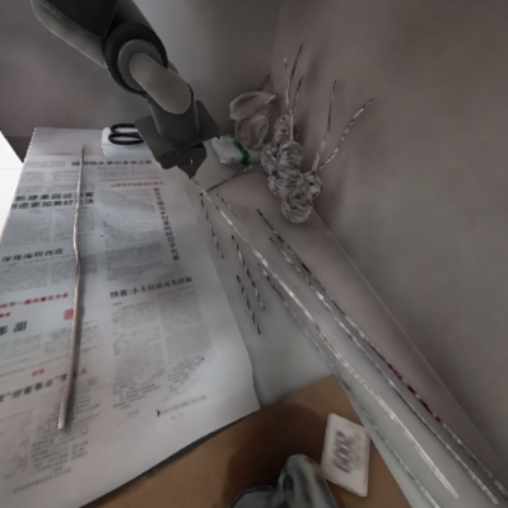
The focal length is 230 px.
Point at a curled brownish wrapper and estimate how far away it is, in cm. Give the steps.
Location: (256, 125)
Edge pixels: (229, 104), (269, 115)
Span in the image = sqrt((269 - 229)**2 + (115 - 104)**2) = 41 px
Actual span ~ 9.5 cm
Distance = focal length * actual span / span in the image = 230 * 9.5 / 41 = 53.3 cm
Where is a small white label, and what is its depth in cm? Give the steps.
Location: (345, 448)
Edge pixels: (322, 453), (369, 456)
Span in the image = sqrt((369 - 322)**2 + (456 - 453)**2) = 47 px
Actual span ~ 4.9 cm
Distance = focal length * actual span / span in the image = 230 * 4.9 / 47 = 24.0 cm
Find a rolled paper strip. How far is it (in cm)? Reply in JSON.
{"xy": [355, 374], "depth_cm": 23.2}
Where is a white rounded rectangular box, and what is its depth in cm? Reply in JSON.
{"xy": [136, 149], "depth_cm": 47.4}
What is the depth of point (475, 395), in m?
0.280
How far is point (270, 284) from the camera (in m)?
0.359
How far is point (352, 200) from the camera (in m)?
0.390
